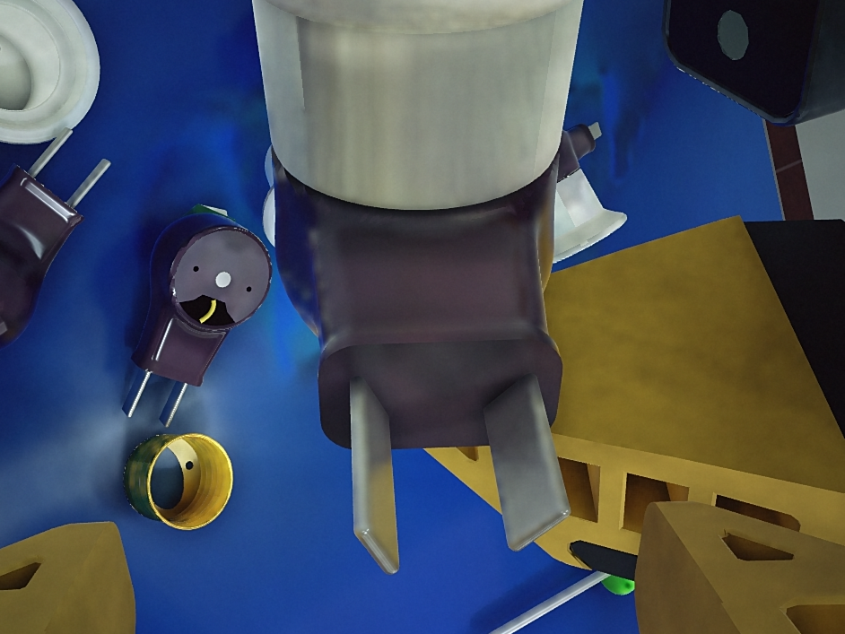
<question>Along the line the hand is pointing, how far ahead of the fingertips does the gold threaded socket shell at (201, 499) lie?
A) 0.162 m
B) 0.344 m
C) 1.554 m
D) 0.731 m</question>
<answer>A)</answer>
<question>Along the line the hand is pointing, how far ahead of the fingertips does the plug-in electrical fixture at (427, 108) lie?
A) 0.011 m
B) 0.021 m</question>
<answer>B)</answer>
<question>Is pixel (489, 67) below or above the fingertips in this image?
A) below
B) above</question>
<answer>B)</answer>
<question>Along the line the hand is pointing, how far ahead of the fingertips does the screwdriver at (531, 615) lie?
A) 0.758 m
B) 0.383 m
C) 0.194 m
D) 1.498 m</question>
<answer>C)</answer>
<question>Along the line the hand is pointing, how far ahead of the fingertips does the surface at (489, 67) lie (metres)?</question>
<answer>0.022 m</answer>
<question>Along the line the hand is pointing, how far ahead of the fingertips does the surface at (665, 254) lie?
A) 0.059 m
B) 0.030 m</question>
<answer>A)</answer>
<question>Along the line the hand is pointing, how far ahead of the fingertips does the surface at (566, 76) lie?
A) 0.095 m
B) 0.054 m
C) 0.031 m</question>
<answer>C)</answer>
